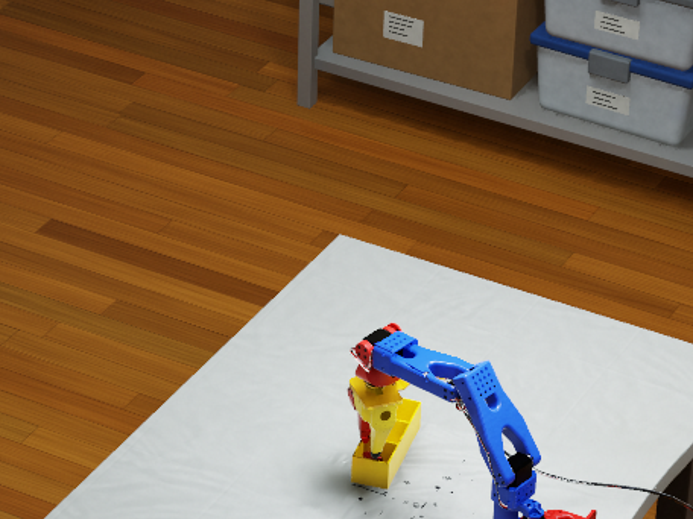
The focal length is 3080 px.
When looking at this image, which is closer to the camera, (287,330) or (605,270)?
(287,330)

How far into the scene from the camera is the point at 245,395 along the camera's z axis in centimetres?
401.2

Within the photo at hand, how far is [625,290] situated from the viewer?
5621 mm

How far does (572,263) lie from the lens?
569.4cm

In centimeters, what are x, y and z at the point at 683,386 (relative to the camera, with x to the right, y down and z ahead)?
(44.4, 16.7, 405.6)

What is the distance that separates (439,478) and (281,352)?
0.34 meters

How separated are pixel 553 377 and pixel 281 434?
385 mm

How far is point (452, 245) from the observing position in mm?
5736

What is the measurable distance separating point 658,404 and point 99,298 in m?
1.76

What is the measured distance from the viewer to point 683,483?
4158 mm

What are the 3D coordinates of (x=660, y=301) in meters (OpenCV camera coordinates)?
(0.571, 0.076, 5.594)

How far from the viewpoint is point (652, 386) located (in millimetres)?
4055

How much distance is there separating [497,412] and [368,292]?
2.006 feet

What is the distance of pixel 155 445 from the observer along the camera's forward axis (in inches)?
154.09

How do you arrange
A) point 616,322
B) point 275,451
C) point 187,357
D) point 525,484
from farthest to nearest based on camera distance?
1. point 187,357
2. point 616,322
3. point 275,451
4. point 525,484

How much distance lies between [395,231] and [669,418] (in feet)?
5.99

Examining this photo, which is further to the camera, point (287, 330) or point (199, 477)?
point (287, 330)

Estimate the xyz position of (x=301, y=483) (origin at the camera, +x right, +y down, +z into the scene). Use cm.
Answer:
(-5.6, 28.1, 385.4)

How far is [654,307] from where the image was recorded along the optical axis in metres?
5.58

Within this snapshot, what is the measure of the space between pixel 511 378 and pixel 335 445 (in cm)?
28.1

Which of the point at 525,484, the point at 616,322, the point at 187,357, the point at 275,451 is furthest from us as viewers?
the point at 187,357

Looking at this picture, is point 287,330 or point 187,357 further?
point 187,357

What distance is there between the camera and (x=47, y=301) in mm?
5540
